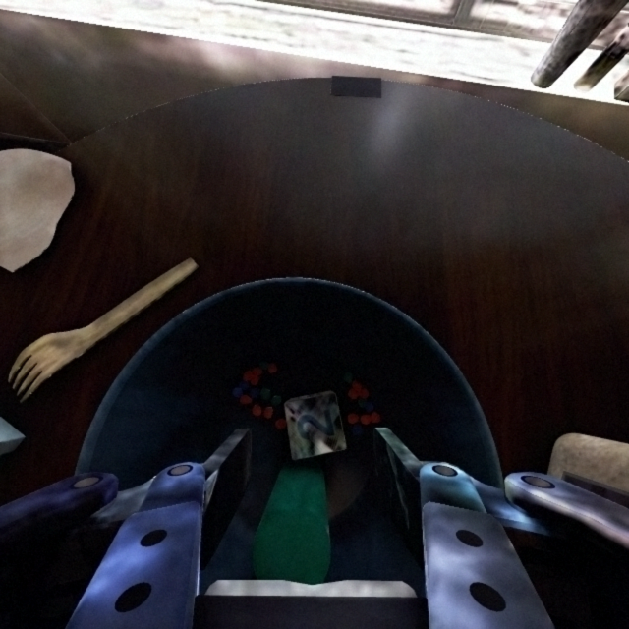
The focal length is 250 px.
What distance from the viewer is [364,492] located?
0.153 meters

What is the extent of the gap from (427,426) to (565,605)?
0.085 metres

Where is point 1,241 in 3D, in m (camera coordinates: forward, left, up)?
(0.193, 0.245, 0.057)

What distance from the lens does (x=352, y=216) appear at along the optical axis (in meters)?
0.208

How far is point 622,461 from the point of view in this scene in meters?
0.124

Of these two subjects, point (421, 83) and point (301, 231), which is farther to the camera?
point (421, 83)

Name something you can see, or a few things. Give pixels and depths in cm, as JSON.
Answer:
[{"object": "cream fork", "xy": [55, 345], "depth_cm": 16.8}, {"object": "number block", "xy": [306, 420], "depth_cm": 13.6}]

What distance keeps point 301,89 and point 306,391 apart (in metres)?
0.286

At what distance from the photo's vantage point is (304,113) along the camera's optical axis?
0.779 feet

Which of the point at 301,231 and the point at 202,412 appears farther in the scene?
the point at 301,231

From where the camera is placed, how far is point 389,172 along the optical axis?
0.219 m

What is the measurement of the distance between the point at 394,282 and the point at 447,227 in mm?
68

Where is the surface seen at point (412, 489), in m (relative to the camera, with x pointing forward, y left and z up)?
(0.064, -0.025, -0.045)

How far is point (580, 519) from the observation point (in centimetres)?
4.6

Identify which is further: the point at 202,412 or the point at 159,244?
the point at 159,244

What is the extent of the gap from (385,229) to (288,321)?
120mm

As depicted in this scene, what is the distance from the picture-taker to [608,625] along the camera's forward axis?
0.155 feet

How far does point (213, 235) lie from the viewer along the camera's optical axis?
204 millimetres
